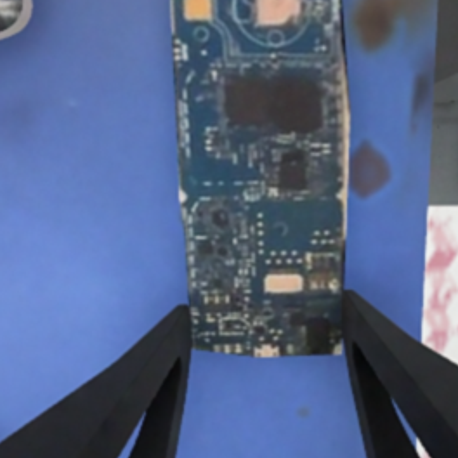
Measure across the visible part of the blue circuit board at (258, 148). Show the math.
Actual size ~ 5.0 cm
Opposite edges: (177, 152), (348, 144)
Size in pixels = sqrt((348 - 177)**2 + (152 - 144)**2) = 171 px
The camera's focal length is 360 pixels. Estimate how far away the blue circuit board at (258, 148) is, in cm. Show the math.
Depth = focal length * actual size / size in pixels = 360 * 5.0 / 171 = 10.5 cm
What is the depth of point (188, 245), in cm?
10.8
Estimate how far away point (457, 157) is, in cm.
65.4
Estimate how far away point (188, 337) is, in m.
0.107
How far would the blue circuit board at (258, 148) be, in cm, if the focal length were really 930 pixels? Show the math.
Depth = focal length * actual size / size in pixels = 930 * 5.0 / 171 = 27.2 cm
